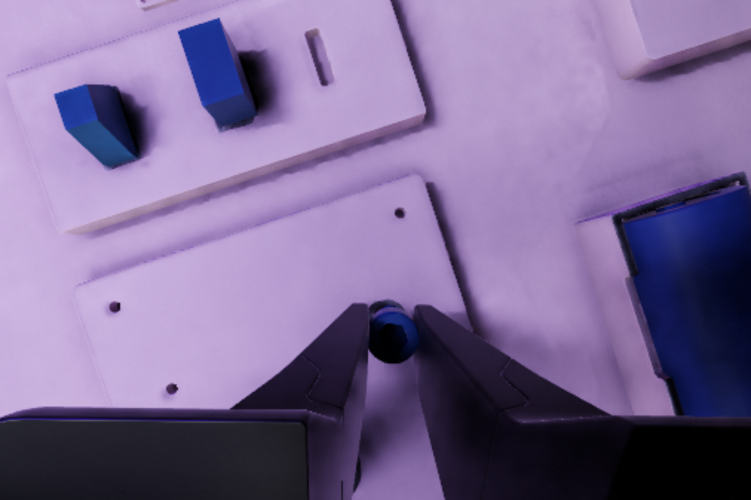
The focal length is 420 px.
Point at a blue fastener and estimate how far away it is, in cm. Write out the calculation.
Position in the image: (386, 339)
Opposite edges: (393, 306), (393, 363)
Span in pixels = 363 - 306 = 57 px
Physical span ≈ 1.4 cm
Distance from the camera = focal length · physical span / span in pixels = 420 · 1.4 / 57 = 10.3 cm
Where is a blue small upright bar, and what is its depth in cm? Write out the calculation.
Position in the image: (104, 116)
Opposite edges: (82, 84), (109, 167)
Span in pixels = √((109 - 82)² + (167 - 84)²) = 87 px
Physical span ≈ 2.3 cm
Distance from the camera = focal length · physical span / span in pixels = 420 · 2.3 / 87 = 11.1 cm
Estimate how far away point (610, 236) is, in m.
0.119
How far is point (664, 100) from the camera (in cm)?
13.7
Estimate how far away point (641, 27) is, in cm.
12.3
